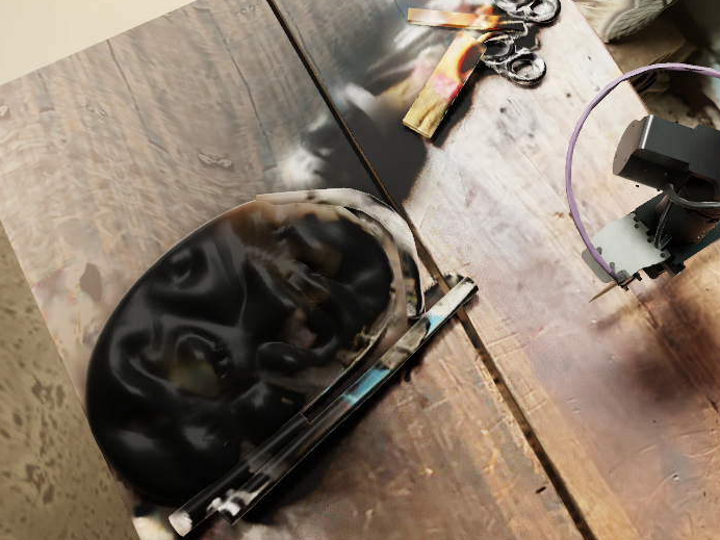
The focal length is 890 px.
Question: How far from the camera would you say the surface at (355, 253) is (mm)?
Answer: 1025 mm

Question: Checking: how far is the flat yellow block near (457, 72) from my camera right now (mm)?
Answer: 1104 mm

Question: Of the two, the surface at (203, 387) and the scissors near (557, 3), which is closest to the camera?
Answer: the surface at (203, 387)

Question: Camera-to-surface at (163, 391) range (mm)?
Answer: 966 mm

Question: What's the z-distance of the surface at (331, 280) from the camera (mm)?
Answer: 1016 mm

Question: At what distance from the camera does the surface at (168, 462) appear (mm)?
Answer: 953 mm

Question: Could you estimate how far the surface at (393, 291) is from the camera (mm)?
Answer: 1030 mm

